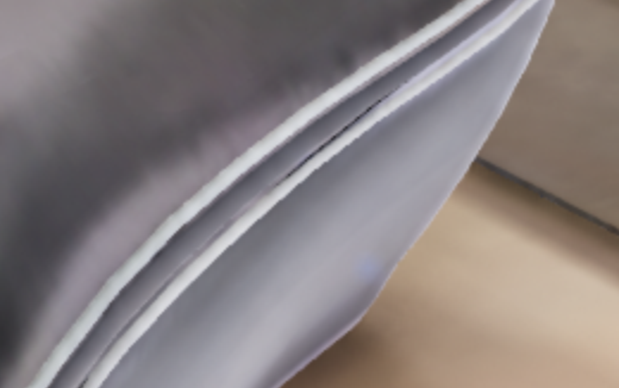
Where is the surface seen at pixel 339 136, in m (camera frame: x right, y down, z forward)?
(0.005, -0.010, 0.761)

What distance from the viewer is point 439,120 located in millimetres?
802

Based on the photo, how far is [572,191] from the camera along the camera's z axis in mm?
900

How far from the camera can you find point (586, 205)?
0.895m

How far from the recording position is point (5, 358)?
2.194 ft

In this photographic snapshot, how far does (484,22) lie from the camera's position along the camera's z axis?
2.617 ft

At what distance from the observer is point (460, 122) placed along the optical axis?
81.5 cm

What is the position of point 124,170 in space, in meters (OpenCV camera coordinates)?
(-0.029, -0.004, 0.708)

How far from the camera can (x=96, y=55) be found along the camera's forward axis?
718 mm

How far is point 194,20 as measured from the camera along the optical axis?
29.12 inches

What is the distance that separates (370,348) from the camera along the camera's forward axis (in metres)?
0.848

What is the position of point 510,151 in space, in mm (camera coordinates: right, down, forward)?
(41, -9, 917)
